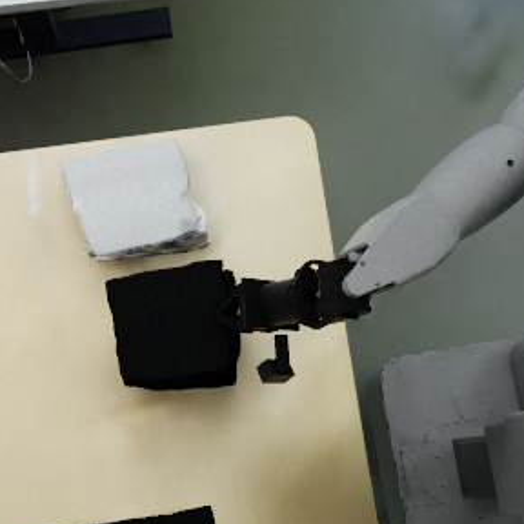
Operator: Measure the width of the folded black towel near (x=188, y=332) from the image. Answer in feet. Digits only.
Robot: 0.5
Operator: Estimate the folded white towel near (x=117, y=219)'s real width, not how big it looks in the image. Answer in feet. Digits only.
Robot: 0.6
